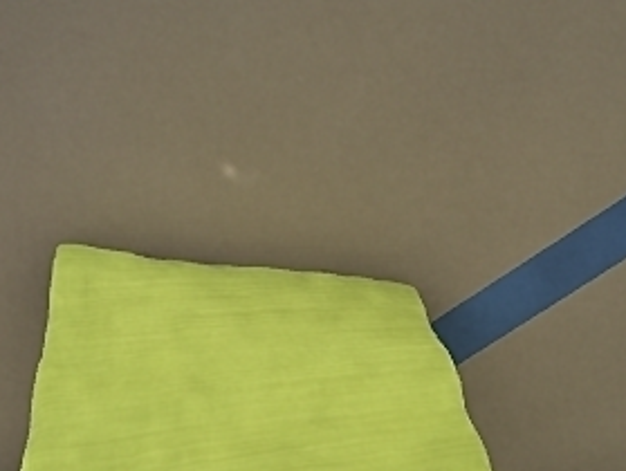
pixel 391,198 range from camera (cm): 17
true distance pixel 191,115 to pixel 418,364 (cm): 5
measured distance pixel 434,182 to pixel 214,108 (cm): 4
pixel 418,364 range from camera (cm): 15
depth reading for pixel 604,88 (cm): 16
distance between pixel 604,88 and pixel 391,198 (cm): 3
